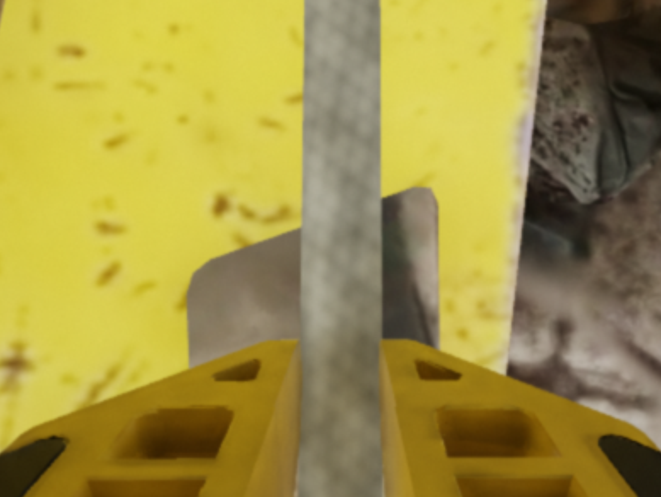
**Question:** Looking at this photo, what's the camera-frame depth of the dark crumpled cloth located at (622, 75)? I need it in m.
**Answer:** 0.643 m

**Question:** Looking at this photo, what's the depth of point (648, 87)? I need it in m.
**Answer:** 0.641 m

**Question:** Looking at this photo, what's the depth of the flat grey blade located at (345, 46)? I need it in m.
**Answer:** 0.100 m

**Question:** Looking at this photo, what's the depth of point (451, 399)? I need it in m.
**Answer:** 0.072 m

